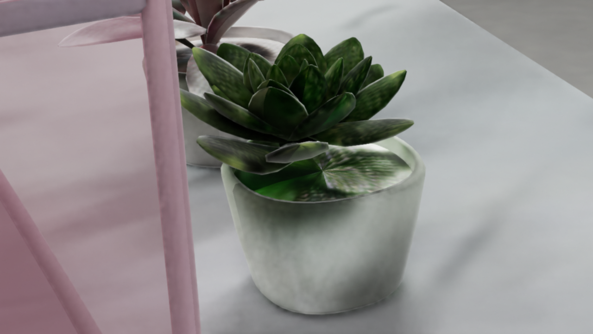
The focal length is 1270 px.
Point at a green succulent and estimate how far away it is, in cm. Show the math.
Location: (351, 218)
Edge pixels: (285, 45), (339, 312)
Span in pixels = sqrt((339 - 285)**2 + (312 - 45)**2) = 272 px
Actual span ~ 8.1 cm
Distance = focal length * actual span / span in pixels = 1270 * 8.1 / 272 = 37.8 cm
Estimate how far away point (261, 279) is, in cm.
38.1
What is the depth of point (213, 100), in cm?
35.3
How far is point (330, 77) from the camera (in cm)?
37.0
